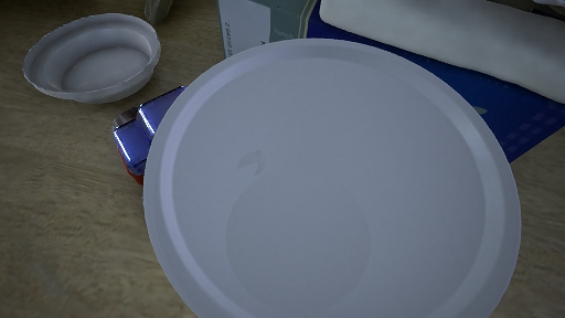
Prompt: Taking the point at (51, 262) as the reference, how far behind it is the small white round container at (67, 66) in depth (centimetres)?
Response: about 7.0cm

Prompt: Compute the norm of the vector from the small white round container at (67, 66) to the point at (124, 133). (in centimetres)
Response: about 13.1cm

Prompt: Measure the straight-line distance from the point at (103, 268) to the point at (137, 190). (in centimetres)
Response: about 4.6cm

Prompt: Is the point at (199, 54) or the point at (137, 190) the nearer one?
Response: the point at (137, 190)

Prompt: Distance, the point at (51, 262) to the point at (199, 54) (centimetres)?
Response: about 17.6cm

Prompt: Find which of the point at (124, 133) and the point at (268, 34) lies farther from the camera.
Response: the point at (268, 34)

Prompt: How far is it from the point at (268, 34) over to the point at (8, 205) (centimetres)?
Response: about 18.4cm

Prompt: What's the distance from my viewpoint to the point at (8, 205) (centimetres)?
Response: about 16.9cm

